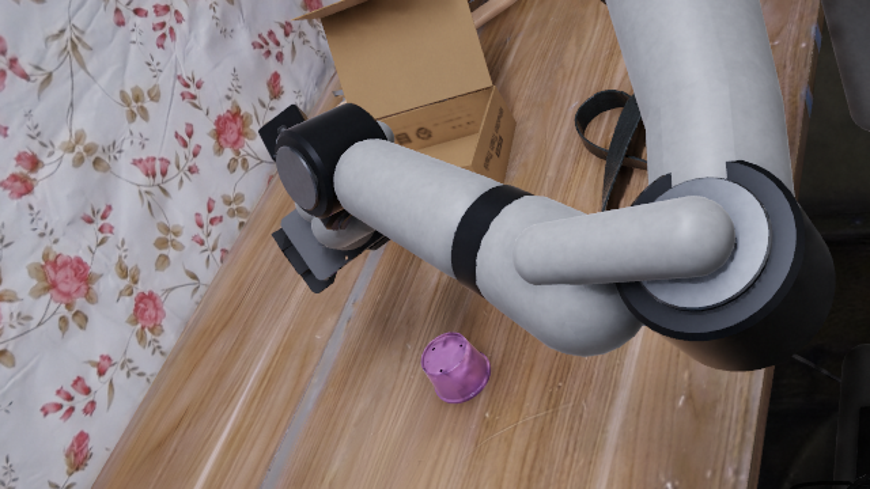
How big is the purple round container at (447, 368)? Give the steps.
True size ≈ 6.8 cm
Edge pixels: (429, 343), (479, 393)
Apparent size = √((479 - 429)² + (393 - 343)²) = 71 px
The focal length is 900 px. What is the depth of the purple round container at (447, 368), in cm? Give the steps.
Distance = focal length · true size / apparent size = 900 · 6.8 / 71 = 86.2 cm
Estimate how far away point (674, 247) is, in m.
0.383
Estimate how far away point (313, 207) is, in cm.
59.4
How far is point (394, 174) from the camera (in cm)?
53.4
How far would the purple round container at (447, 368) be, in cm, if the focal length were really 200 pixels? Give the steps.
Distance = focal length · true size / apparent size = 200 · 6.8 / 71 = 19.2 cm
